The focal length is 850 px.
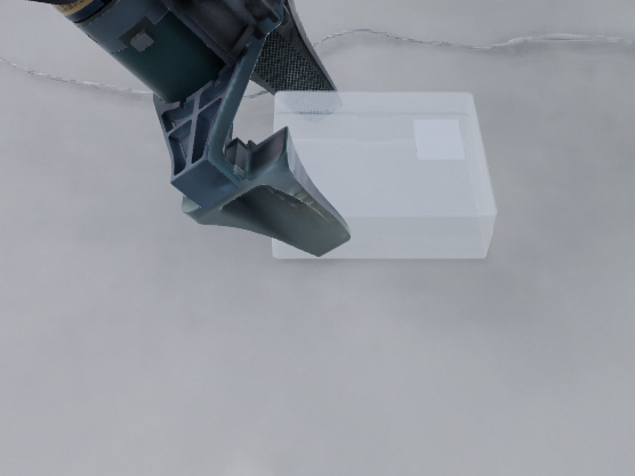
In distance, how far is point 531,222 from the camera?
17.61 inches

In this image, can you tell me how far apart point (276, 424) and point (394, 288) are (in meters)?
0.09

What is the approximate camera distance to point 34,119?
1.608 ft

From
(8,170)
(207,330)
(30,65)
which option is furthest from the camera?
(30,65)

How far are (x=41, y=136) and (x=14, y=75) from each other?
59 mm

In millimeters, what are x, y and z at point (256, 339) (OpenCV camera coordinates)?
(-29, 47, 396)

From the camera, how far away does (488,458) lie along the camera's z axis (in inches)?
14.14

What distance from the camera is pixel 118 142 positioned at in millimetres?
479

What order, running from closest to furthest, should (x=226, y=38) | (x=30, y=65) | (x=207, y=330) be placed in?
(x=226, y=38) → (x=207, y=330) → (x=30, y=65)

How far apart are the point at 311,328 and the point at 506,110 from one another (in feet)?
0.64

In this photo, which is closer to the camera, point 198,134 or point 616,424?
point 198,134

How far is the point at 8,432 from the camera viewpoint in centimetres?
36.2

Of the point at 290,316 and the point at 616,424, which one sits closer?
the point at 616,424

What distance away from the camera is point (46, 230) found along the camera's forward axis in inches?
17.17

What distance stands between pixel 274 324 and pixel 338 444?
0.224 ft

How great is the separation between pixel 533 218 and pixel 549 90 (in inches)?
4.26

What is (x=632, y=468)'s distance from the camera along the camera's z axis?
0.36 meters

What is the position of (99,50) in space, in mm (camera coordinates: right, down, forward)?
(-136, -117, 532)

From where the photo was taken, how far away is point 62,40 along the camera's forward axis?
1.766ft

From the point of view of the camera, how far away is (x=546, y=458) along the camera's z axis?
360mm

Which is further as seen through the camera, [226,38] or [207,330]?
[207,330]

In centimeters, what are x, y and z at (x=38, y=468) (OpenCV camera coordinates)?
(-11.6, 9.6, 35.2)

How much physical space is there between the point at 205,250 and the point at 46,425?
0.378 ft
